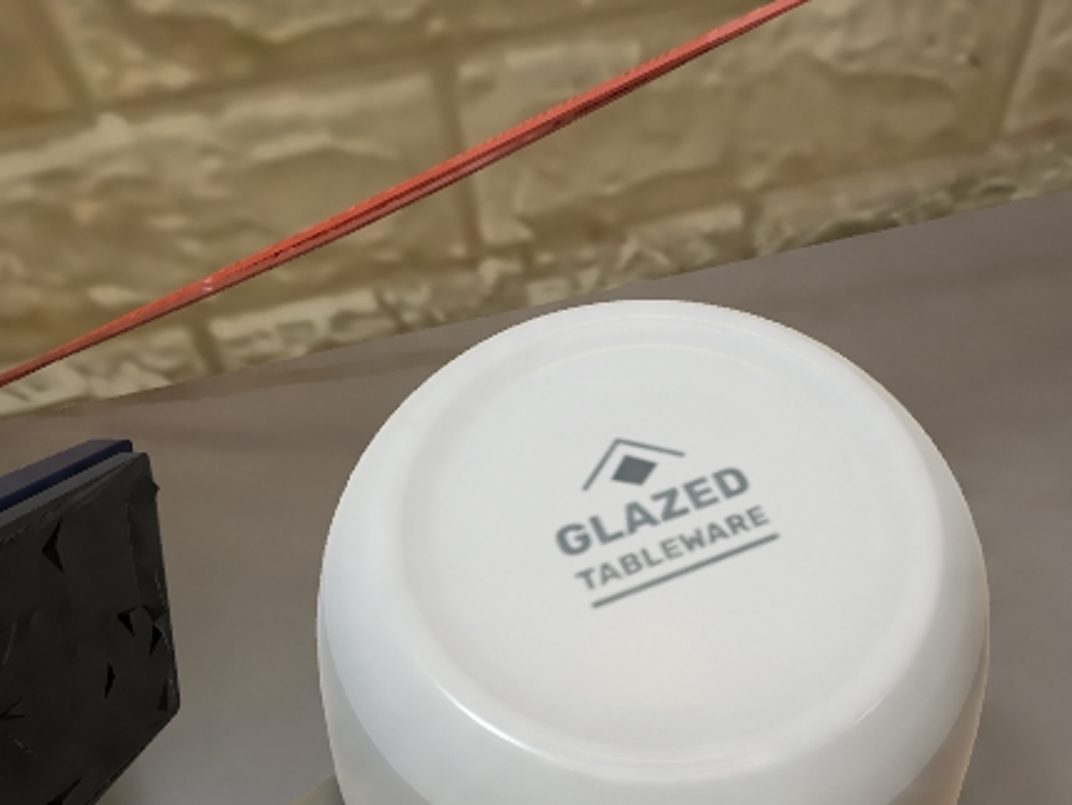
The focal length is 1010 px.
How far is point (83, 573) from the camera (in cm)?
7.8
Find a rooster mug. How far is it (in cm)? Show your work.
Pixel: (780, 653)
Edges: (319, 676), (987, 676)
Size in the image = 987 − 319 = 668 px
Real size ≈ 5.2 cm
Depth = focal length × real size / size in the image = 1010 × 5.2 / 668 = 7.9 cm
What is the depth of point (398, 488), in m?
0.083
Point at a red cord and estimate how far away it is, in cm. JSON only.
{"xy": [253, 268], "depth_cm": 18.7}
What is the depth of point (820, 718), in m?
0.071
